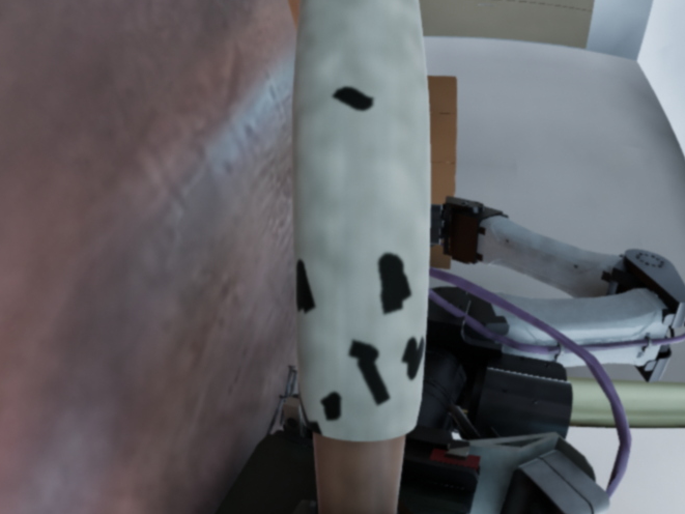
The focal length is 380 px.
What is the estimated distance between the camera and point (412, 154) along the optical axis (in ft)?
0.227

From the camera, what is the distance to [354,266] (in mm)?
67

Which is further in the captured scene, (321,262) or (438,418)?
(438,418)

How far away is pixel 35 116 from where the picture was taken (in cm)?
6.6

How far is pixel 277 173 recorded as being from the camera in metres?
0.192

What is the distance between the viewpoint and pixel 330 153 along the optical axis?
0.068 metres

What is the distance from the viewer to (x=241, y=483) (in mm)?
142

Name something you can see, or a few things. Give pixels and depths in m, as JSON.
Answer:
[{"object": "rubber mallet", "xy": [358, 81], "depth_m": 0.066}]

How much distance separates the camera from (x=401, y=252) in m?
0.068

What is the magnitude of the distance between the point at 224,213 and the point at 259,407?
104 millimetres

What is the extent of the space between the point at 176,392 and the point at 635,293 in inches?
14.73

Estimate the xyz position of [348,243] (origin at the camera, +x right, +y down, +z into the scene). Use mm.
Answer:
(1, -2, 67)

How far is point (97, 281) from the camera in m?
0.090

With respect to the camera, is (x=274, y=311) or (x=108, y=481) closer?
(x=108, y=481)

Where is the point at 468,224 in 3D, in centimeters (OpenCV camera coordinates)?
(17.3, -4.6, 50.0)

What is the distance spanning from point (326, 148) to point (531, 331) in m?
0.258

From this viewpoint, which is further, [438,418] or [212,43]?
[438,418]

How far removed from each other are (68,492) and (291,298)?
16.1cm
